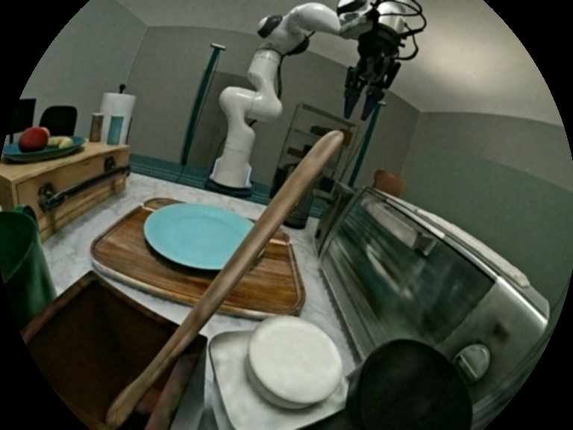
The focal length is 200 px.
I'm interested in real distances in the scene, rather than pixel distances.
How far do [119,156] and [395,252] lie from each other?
662mm

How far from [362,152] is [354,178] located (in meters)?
0.158

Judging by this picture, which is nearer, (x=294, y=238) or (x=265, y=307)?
(x=265, y=307)

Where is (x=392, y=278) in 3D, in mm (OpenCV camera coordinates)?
(133, 80, 221)

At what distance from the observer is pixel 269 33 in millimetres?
516

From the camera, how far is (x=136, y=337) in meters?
0.086

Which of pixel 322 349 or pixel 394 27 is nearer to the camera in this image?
pixel 322 349

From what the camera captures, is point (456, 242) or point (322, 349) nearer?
point (322, 349)

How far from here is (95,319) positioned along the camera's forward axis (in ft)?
0.249

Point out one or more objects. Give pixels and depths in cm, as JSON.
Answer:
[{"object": "brown pepper shaker", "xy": [92, 136], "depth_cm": 36.2}, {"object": "wooden spoon", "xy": [286, 203], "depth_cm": 8.1}]

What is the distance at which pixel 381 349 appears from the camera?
0.091m

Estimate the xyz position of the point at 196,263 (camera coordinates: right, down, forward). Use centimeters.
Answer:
(-15.0, 8.1, 30.7)

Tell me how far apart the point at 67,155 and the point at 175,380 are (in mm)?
492

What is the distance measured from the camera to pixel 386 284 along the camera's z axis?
0.735 feet

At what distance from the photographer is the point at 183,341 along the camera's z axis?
0.066 meters

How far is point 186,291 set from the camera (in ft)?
0.816

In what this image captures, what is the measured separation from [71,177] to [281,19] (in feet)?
2.612

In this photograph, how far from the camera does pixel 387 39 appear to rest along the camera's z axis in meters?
0.232
